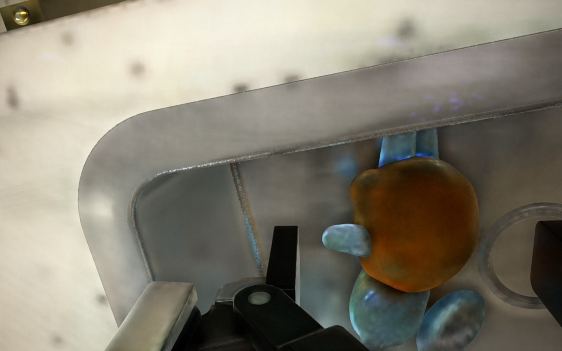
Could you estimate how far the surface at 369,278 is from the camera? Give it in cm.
approximately 18.7cm
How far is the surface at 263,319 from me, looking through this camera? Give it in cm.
approximately 10.7cm
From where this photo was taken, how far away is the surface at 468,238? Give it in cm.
approximately 16.9cm
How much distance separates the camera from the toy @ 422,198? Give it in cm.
approximately 16.4cm
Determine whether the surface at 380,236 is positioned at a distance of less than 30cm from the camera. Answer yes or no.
yes
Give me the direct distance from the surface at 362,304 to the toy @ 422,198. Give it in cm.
approximately 4.3cm
